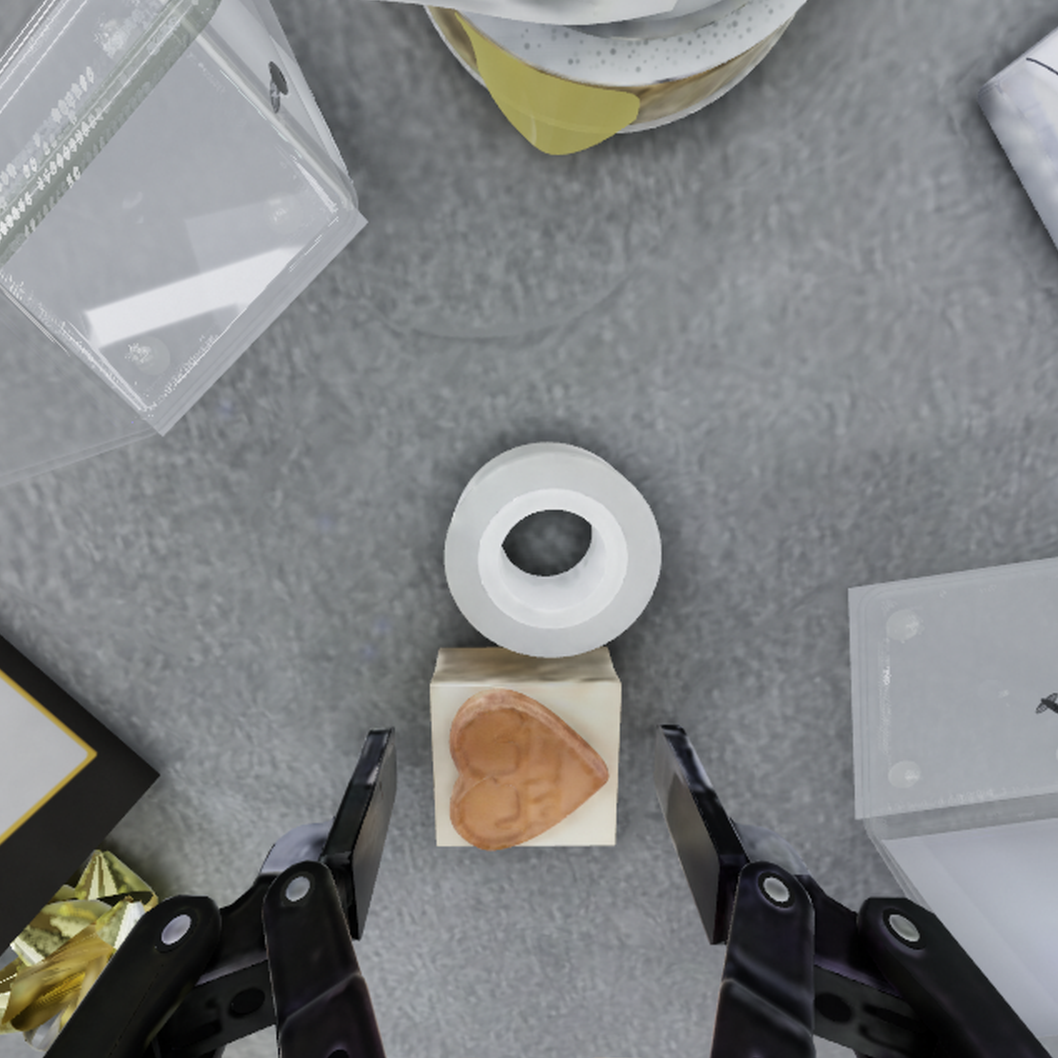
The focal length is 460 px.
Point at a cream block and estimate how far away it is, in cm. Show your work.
Position in the image: (557, 780)
Edges: (433, 750), (617, 748)
Span in pixels = sqrt((617 - 433)**2 + (750 - 748)**2) = 184 px
True span ~ 5.0 cm
Depth = focal length * true span / span in pixels = 460 * 5.0 / 184 = 12.5 cm
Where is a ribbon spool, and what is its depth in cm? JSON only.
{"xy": [583, 99], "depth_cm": 10.0}
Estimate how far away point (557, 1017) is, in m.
0.167
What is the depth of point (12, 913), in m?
0.106
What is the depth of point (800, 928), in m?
0.078
